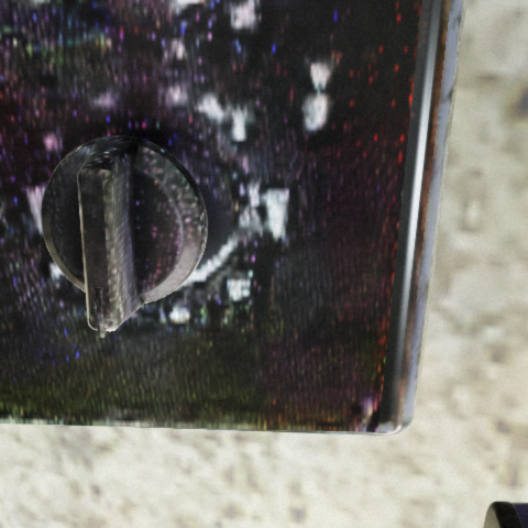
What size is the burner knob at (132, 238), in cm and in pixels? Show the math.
Actual size ≈ 4.3 cm
Edge pixels: (73, 149), (169, 294)
Size in the image = √((169 − 73)² + (294 − 149)²) = 174 px
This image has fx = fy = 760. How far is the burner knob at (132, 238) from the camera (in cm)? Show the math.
Depth = focal length × actual size ÷ size in the image = 760 × 4.3 ÷ 174 = 18.8 cm
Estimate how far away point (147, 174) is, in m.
0.181
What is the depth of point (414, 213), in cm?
20.5
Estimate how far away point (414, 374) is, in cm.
22.6
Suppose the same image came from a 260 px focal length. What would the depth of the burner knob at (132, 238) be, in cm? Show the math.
Depth = focal length × actual size ÷ size in the image = 260 × 4.3 ÷ 174 = 6.4 cm
